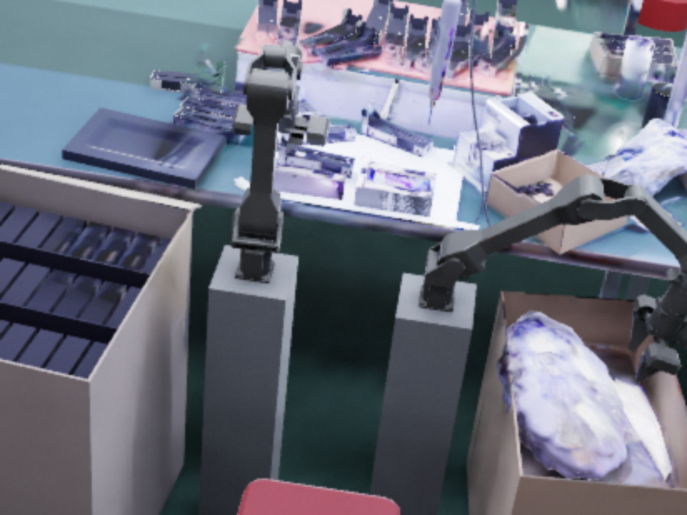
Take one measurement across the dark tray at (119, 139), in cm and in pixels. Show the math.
Real size ≈ 28.5 cm
Edge pixels: (78, 132), (213, 163)
Size in the image = √((213 - 78)² + (163 - 132)²) = 139 px
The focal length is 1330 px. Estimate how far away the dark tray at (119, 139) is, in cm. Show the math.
Distance from the camera = focal length · real size / size in the image = 1330 · 28.5 / 139 = 272.7 cm
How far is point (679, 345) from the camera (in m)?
3.537
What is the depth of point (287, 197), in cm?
266.0
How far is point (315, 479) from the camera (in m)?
2.964
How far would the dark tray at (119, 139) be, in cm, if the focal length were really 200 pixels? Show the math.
Distance from the camera = focal length · real size / size in the image = 200 · 28.5 / 139 = 41.0 cm
